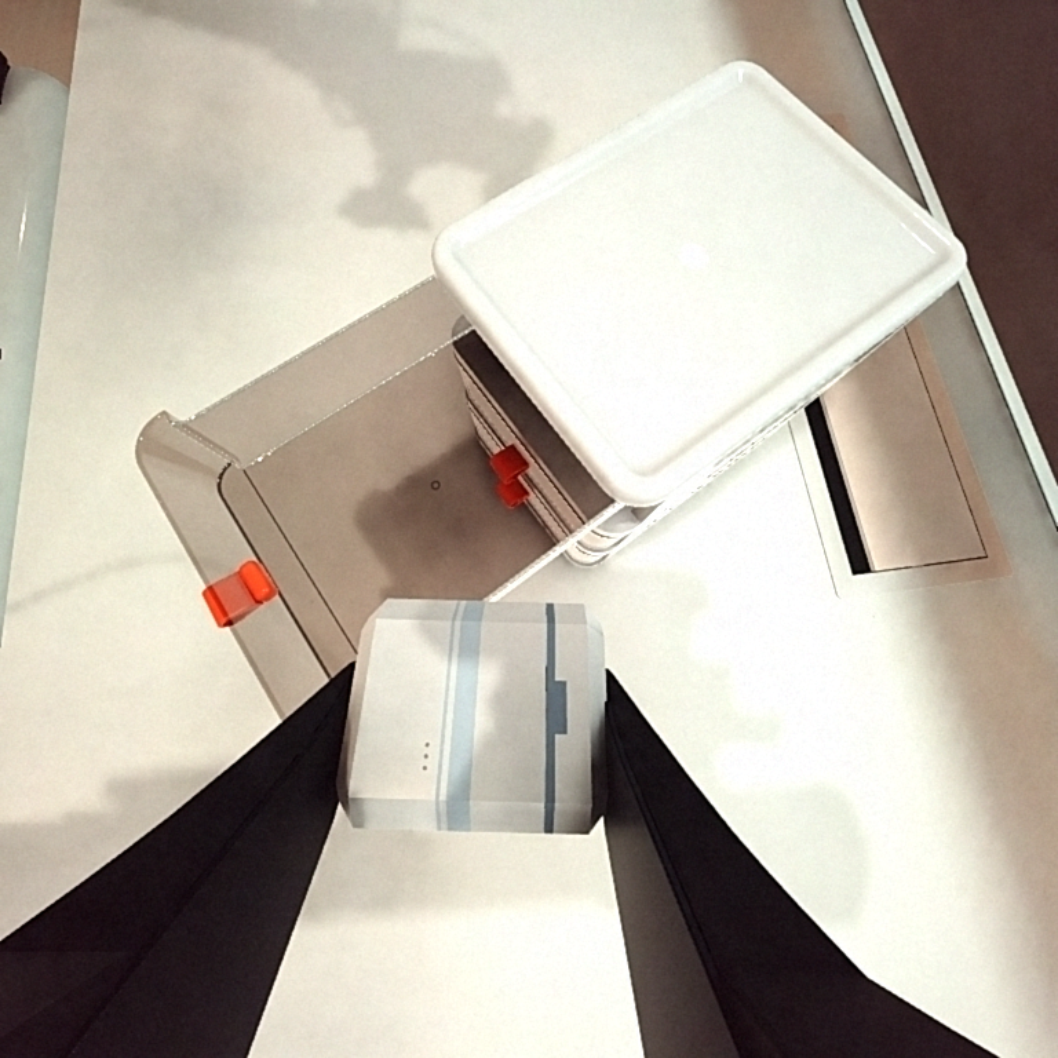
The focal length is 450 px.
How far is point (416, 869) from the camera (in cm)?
26.0
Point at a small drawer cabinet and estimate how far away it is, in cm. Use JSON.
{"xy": [679, 328], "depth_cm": 16.4}
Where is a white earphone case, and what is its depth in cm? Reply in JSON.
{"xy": [500, 759], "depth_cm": 8.7}
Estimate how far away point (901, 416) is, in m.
0.320
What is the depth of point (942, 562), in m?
0.299
